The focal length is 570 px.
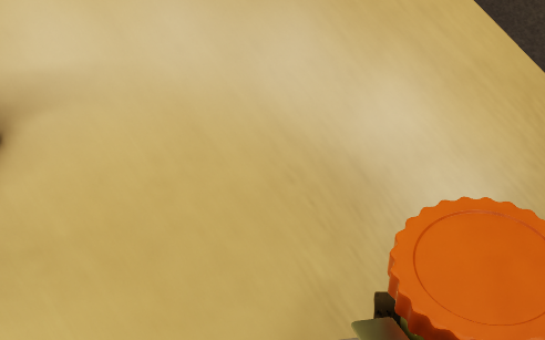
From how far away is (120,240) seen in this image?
317 mm

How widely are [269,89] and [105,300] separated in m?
0.151

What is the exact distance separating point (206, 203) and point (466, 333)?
0.726 ft

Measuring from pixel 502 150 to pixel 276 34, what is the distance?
0.519 feet

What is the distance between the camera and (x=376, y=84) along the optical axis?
1.155ft

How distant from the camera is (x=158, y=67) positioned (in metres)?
0.369

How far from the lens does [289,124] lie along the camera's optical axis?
1.126ft

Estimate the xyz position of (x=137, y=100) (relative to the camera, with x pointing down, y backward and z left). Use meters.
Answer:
(-0.039, -0.359, 0.075)

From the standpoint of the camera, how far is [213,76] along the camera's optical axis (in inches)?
14.30

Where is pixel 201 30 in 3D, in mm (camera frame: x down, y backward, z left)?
(-85, -381, 41)

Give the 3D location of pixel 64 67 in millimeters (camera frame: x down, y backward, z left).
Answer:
(-58, -374, 117)

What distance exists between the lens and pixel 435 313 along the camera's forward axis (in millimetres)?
121

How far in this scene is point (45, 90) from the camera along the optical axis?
0.367m

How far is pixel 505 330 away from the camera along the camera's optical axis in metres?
0.116

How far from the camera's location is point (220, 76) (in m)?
0.363

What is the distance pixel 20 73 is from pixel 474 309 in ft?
1.066

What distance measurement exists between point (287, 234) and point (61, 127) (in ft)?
0.467
